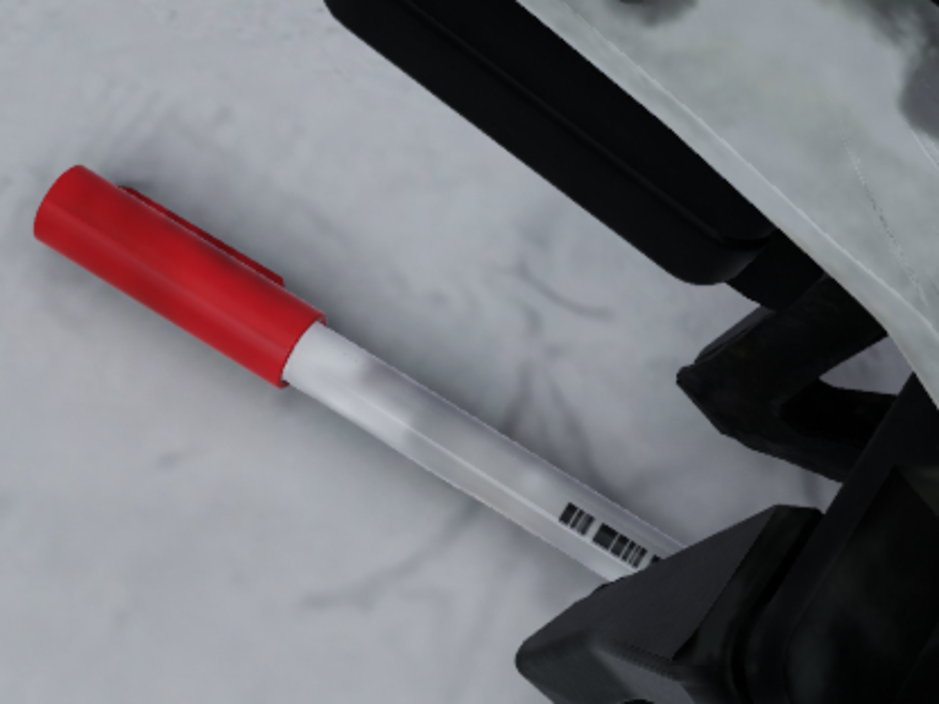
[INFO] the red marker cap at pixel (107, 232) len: 42mm
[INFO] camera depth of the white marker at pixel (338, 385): 371mm
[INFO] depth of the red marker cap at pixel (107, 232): 379mm
